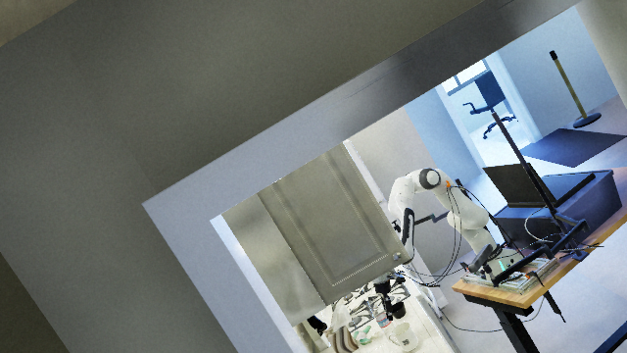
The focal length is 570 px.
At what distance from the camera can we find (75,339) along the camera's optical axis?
1.026 metres

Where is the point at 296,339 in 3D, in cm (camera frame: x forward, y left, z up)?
(114.9, 3.4, -32.7)

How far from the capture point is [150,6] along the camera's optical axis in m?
0.962

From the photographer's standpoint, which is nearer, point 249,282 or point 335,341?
point 249,282

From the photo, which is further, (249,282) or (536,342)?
(536,342)

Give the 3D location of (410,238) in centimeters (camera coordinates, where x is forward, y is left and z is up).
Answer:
(255.0, -43.3, -27.6)

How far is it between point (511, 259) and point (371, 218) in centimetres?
105.8

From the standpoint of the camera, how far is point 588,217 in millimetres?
2802

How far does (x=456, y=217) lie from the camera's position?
2.852 meters

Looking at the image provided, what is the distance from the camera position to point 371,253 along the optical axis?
219.2 cm

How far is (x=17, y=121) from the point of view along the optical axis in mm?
975

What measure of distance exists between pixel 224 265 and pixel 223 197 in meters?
0.120

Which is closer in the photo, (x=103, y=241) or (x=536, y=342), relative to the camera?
(x=103, y=241)

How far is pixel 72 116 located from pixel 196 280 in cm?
35.2

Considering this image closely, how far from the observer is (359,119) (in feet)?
3.239

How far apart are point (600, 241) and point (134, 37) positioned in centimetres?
248.9

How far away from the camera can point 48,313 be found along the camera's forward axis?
3.339ft
